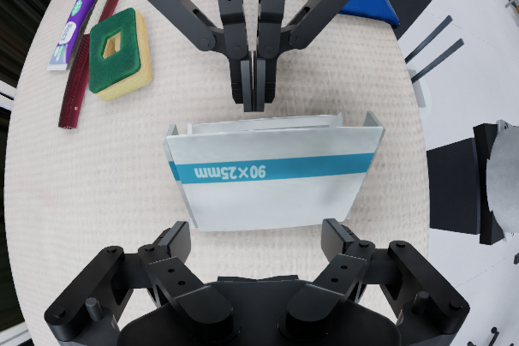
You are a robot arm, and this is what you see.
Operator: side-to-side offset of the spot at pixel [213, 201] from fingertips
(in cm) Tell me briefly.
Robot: 2.8 cm left or so.
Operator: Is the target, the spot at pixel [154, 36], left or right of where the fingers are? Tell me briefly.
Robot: Should be left.
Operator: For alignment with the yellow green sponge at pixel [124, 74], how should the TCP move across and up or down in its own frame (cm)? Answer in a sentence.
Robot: Go 13.4 cm left and 12.7 cm up.
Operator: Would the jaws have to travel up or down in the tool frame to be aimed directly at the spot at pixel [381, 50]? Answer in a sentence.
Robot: It's up in the gripper's frame.
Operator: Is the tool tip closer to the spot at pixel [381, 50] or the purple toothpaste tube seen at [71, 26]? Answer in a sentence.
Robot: The spot at pixel [381, 50] is the nearer one.
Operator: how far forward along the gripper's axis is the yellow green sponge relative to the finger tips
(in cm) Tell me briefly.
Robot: 7.1 cm along the approach axis.
